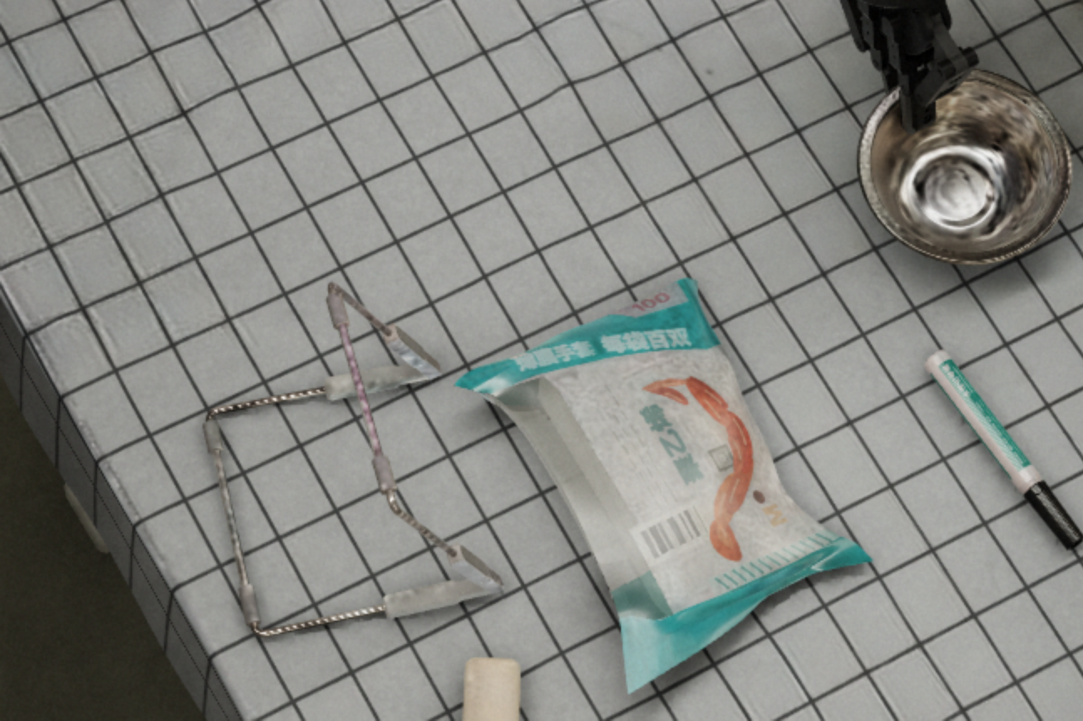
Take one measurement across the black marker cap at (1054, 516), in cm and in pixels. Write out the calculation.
Actual size ≈ 4.5 cm
Edge pixels: (1032, 486), (1076, 546)
Size in pixels = √((1076 − 1032)² + (546 − 486)²) = 74 px
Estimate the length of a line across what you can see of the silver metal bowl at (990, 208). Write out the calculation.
Actual size ≈ 13.5 cm
Edge pixels: (862, 192), (1069, 148)
Size in pixels = √((1069 − 862)² + (192 − 148)²) = 212 px
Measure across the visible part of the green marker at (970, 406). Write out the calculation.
Actual size ≈ 10.4 cm
Edge pixels: (931, 354), (1032, 486)
Size in pixels = √((1032 − 931)² + (486 − 354)²) = 166 px
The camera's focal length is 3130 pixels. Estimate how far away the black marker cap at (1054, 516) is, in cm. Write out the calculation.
Distance from the camera = focal length × actual size / size in pixels = 3130 × 4.5 / 74 = 190.3 cm
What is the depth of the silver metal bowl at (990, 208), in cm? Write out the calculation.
Distance from the camera = focal length × actual size / size in pixels = 3130 × 13.5 / 212 = 199.3 cm
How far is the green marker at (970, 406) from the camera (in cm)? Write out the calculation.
Distance from the camera = focal length × actual size / size in pixels = 3130 × 10.4 / 166 = 196.1 cm
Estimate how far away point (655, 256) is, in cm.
197.0
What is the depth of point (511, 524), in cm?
189.0
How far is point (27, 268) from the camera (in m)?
1.934
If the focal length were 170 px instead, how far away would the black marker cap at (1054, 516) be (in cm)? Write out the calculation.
Distance from the camera = focal length × actual size / size in pixels = 170 × 4.5 / 74 = 10.3 cm
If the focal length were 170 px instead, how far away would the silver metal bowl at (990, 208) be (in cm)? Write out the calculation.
Distance from the camera = focal length × actual size / size in pixels = 170 × 13.5 / 212 = 10.8 cm
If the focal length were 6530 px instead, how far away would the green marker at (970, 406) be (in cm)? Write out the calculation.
Distance from the camera = focal length × actual size / size in pixels = 6530 × 10.4 / 166 = 409.1 cm
